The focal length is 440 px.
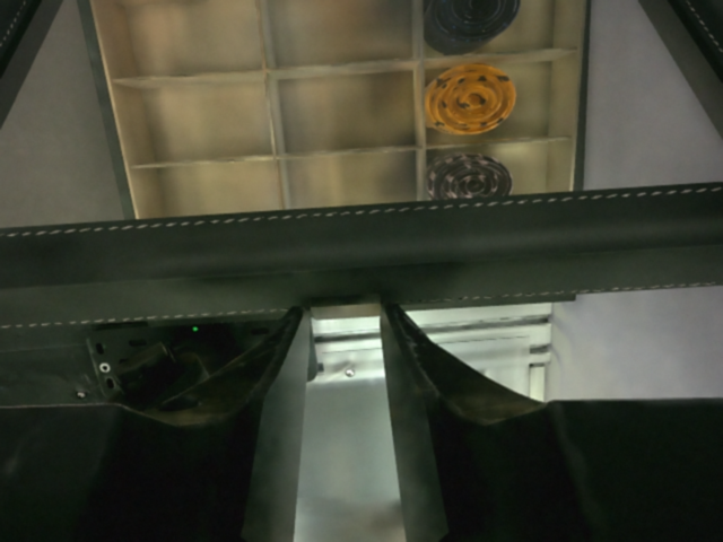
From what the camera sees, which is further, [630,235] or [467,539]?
[630,235]

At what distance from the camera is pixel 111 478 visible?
0.03 meters

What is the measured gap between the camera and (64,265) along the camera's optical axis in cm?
13.7

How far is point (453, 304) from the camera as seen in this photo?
349 millimetres

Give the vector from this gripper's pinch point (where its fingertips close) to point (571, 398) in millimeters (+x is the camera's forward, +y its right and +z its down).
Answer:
(237, 185, 100)

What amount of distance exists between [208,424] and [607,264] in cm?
12.7

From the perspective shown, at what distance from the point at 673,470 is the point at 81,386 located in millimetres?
495

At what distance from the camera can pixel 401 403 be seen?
0.351 feet

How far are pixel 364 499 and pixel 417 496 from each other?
0.42 m

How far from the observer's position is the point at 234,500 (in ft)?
0.21

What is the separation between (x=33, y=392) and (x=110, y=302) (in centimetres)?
38.0

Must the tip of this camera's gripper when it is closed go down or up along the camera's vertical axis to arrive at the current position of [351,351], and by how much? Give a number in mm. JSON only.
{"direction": "down", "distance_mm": 66}

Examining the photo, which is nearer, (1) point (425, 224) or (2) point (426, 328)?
(1) point (425, 224)

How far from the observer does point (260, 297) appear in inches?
5.75

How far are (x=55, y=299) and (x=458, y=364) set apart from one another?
0.415 ft

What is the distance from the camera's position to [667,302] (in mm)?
243

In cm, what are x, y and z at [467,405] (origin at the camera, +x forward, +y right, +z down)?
(6.9, 1.6, 2.1)

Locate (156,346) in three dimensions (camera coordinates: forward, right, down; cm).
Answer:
(30.1, -13.9, 5.1)

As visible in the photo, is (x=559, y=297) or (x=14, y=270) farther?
(x=559, y=297)

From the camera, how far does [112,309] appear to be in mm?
149

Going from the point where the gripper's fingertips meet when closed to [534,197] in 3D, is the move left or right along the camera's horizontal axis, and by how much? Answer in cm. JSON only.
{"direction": "right", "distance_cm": 6.0}

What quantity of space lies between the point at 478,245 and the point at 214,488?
0.10 metres

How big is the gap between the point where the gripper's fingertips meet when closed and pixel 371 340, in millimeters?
275

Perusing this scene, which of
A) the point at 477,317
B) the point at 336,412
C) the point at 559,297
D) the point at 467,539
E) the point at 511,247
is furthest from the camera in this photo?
the point at 336,412

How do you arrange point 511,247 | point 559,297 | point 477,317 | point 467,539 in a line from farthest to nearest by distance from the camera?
1. point 477,317
2. point 559,297
3. point 511,247
4. point 467,539

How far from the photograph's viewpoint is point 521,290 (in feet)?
0.50

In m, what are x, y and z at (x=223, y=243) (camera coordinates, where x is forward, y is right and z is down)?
(0.138, -0.043, -0.009)
